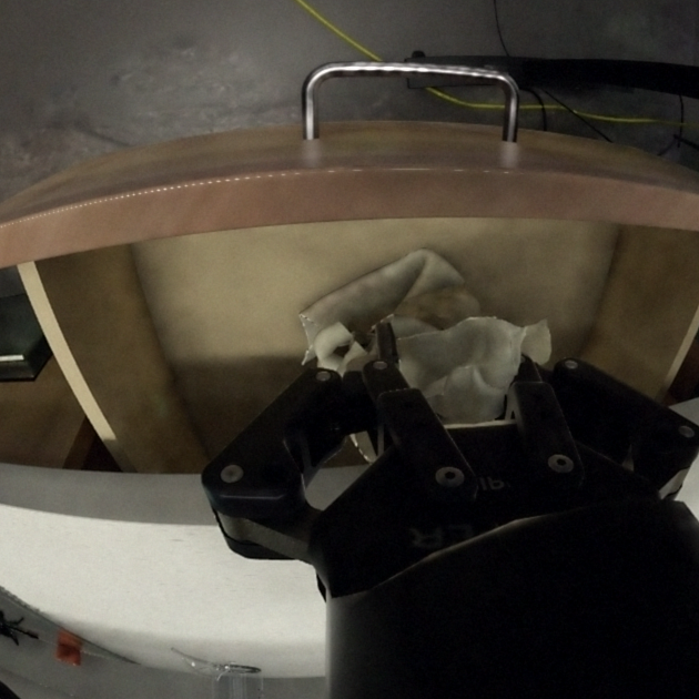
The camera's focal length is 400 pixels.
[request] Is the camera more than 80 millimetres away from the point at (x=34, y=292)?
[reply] Yes.
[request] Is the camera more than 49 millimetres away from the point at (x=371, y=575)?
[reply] Yes.
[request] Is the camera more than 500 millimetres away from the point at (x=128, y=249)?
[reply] No.
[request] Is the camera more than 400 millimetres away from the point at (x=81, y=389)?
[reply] No.
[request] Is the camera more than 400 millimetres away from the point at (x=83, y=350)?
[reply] No.
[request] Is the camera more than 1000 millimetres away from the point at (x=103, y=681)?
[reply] No.
